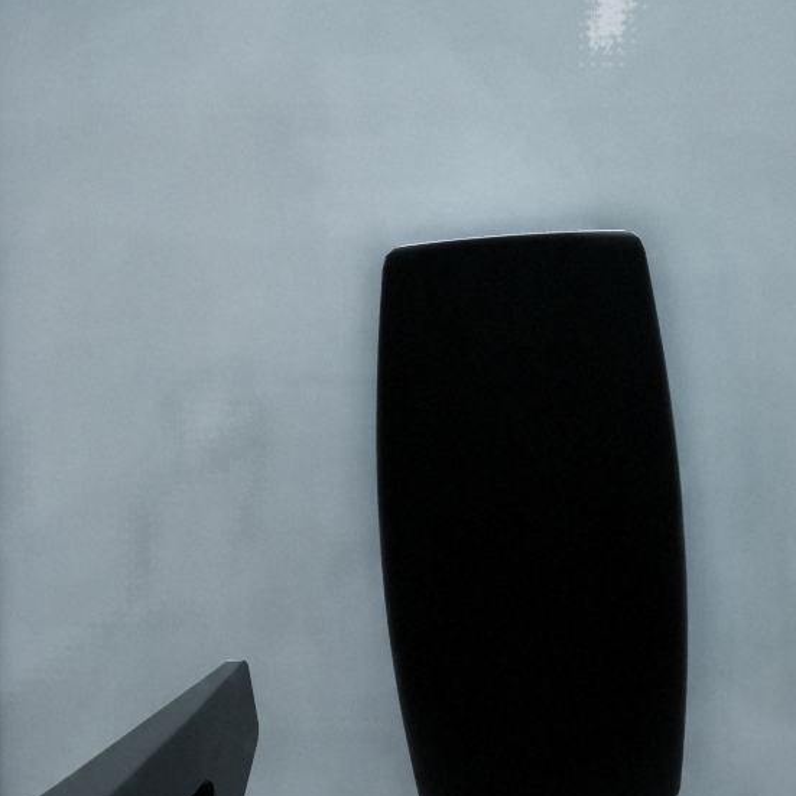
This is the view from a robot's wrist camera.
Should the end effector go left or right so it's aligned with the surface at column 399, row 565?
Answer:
Left.
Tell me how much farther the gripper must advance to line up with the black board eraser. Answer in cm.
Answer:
2.1 cm.
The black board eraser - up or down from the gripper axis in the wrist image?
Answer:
Up.
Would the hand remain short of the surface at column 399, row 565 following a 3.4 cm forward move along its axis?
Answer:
No.
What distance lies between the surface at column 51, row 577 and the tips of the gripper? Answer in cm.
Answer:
12.7 cm.
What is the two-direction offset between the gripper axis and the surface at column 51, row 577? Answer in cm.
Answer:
11.0 cm left, 2.7 cm down.
